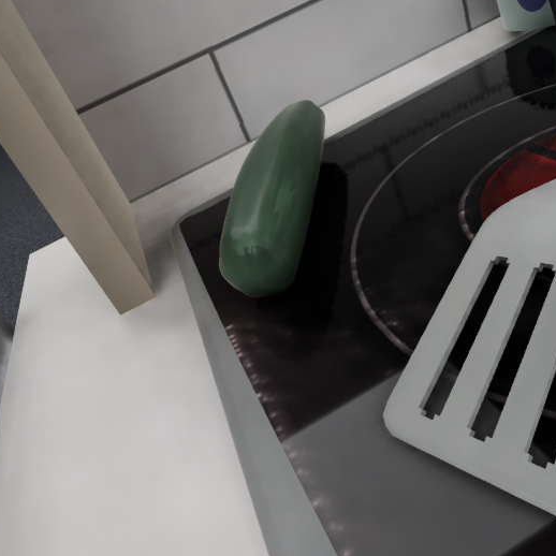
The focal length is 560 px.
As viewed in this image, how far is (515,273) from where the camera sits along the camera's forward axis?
76 mm

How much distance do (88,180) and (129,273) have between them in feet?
0.078

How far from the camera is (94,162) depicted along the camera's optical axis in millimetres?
163

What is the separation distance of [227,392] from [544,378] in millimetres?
52

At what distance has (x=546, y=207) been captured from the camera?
78mm

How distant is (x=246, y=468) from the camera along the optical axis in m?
0.085

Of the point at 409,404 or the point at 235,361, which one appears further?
the point at 235,361

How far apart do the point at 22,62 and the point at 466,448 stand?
0.392ft

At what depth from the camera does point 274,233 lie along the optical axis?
0.105 meters

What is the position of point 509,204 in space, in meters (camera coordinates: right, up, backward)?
(0.034, 0.011, -0.082)

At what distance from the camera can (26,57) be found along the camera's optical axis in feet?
0.443

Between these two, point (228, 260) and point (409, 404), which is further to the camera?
point (228, 260)

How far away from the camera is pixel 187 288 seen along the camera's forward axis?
134 mm

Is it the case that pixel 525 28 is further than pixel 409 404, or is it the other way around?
pixel 525 28

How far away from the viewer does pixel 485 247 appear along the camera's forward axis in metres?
0.081

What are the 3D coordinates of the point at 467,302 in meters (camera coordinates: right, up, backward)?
(0.027, -0.003, -0.079)

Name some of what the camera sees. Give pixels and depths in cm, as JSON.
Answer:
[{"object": "green cucumber", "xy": [264, 262], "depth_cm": 10.4}]

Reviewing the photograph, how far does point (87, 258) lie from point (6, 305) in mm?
1555
